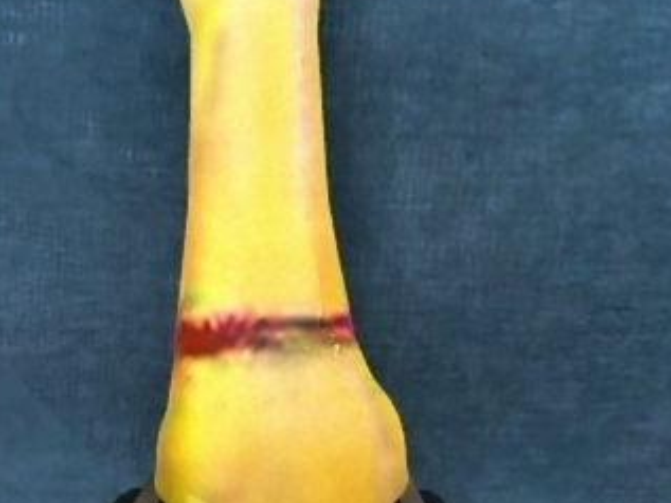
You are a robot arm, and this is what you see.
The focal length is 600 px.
Q: what depth is the surface at x=147, y=309 at
Answer in mm. Digits only.
A: 173
Q: what depth is the surface at x=597, y=478 at
Answer in mm. Digits only.
A: 182
Q: what depth is the surface at x=564, y=91 at
Answer in mm. Digits only.
A: 178
Q: what depth is the surface at x=236, y=108 at
Answer in mm. Digits only.
A: 130
Q: what depth is the surface at x=451, y=197 at
Answer in mm. Digits only.
A: 178
Q: what depth is the surface at x=617, y=60 at
Answer in mm. Digits only.
A: 179
